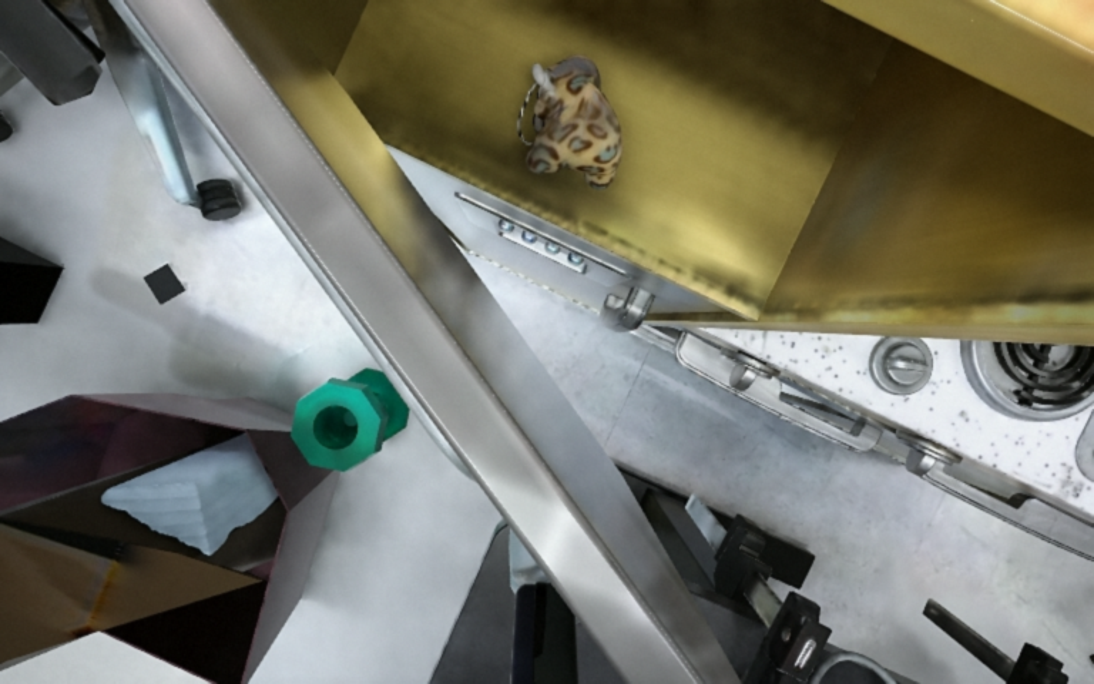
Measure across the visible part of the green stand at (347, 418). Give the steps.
Physical size ≈ 12.4 cm
Edges: (324, 383), (372, 455)
Size in pixels = sqrt((372 - 324)^2 + (455 - 383)^2) = 87 px
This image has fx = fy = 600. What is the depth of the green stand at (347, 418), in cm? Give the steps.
Distance from the camera = focal length * physical size / size in pixels = 600 * 12.4 / 87 = 85.5 cm
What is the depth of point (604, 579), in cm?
8.0
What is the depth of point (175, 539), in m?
0.635
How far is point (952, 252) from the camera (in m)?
0.189
